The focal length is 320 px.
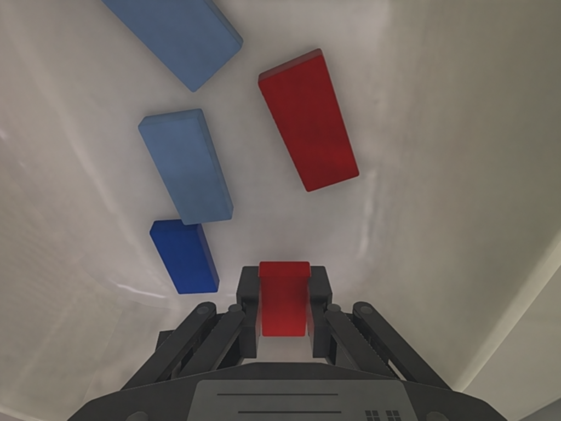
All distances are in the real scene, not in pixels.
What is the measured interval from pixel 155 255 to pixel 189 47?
9.7cm

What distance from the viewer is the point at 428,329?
0.369 ft

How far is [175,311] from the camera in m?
0.17

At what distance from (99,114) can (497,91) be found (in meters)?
0.11

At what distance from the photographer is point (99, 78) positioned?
9.7 centimetres

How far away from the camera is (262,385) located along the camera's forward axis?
0.07 meters

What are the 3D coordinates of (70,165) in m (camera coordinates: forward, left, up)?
(0.117, 0.076, 0.016)

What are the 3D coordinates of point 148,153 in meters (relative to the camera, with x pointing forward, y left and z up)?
(0.114, 0.047, 0.020)

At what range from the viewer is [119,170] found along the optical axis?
0.12 m

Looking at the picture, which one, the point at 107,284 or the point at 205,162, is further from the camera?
the point at 107,284

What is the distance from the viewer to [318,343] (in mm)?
101

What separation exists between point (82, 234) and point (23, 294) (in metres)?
0.03

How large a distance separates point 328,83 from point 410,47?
0.078ft

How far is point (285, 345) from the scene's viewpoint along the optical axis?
15.4cm

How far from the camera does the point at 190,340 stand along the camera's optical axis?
91 mm

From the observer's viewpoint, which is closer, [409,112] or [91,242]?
[409,112]

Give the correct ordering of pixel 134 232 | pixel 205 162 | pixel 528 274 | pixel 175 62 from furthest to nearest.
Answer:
pixel 134 232 > pixel 205 162 > pixel 175 62 > pixel 528 274
